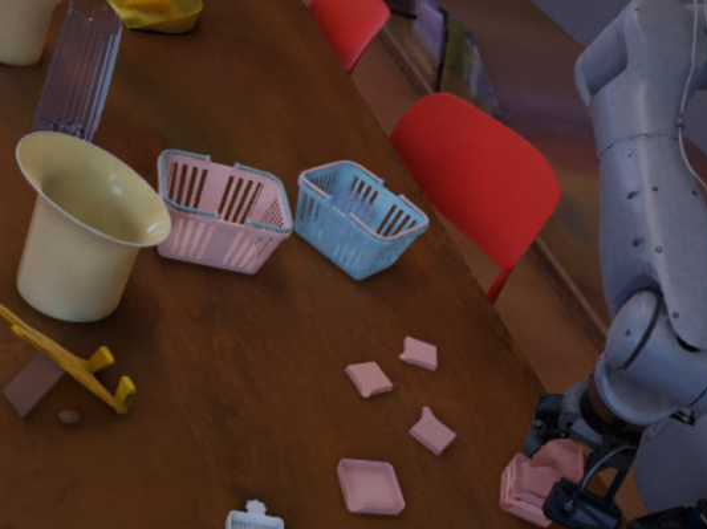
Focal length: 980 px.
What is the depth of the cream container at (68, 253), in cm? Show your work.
Physical size ≈ 18.5 cm
Opposite edges: (93, 144), (93, 320)
Size in pixels = 320 - 144 = 176 px
Distance = focal length · physical size / size in pixels = 980 · 18.5 / 176 = 103.0 cm
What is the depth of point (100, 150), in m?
1.039
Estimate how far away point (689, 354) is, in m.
0.814
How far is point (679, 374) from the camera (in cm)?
81.8
